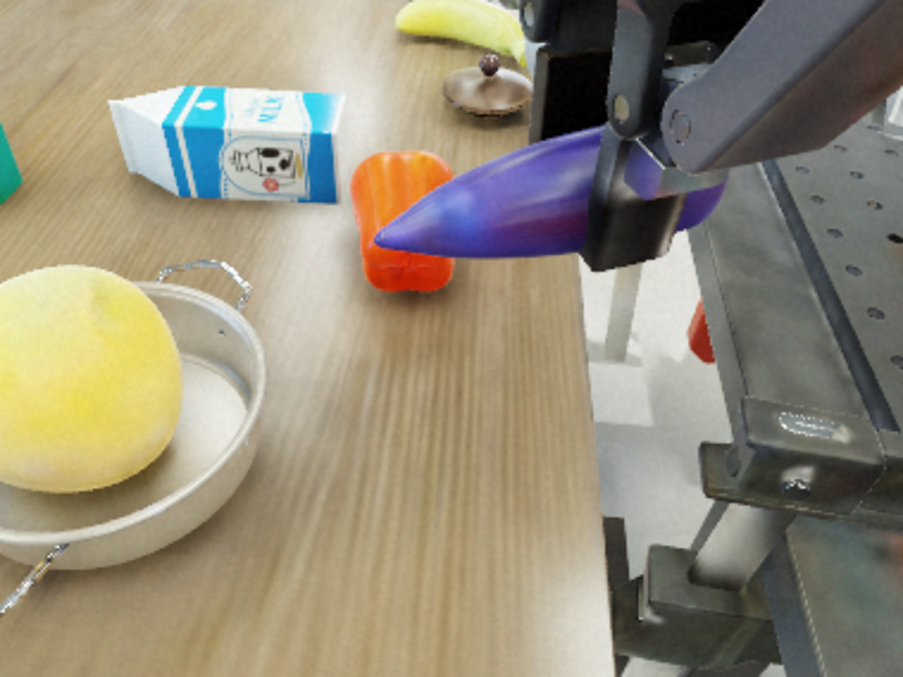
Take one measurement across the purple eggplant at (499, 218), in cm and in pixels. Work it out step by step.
Real size ~ 2.3 cm
Edge pixels: (483, 163), (511, 259)
Apparent size = sqrt((511 - 483)**2 + (259 - 163)**2) = 100 px
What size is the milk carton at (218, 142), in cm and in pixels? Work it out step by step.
Real size ~ 11.1 cm
Edge pixels: (119, 138), (349, 149)
Apparent size = sqrt((349 - 119)**2 + (149 - 138)**2) = 230 px
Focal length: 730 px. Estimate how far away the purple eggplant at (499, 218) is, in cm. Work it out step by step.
Distance from the camera = focal length * real size / apparent size = 730 * 2.3 / 100 = 16.8 cm
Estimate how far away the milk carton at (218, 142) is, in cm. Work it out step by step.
Distance from the camera = focal length * real size / apparent size = 730 * 11.1 / 230 = 35.2 cm
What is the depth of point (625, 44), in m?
0.13
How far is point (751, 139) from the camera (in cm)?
11.2
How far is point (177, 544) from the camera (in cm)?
21.9
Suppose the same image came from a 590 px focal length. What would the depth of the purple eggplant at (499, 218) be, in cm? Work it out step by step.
Distance from the camera = focal length * real size / apparent size = 590 * 2.3 / 100 = 13.6 cm
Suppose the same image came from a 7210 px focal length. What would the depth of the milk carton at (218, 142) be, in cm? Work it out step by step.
Distance from the camera = focal length * real size / apparent size = 7210 * 11.1 / 230 = 348.0 cm
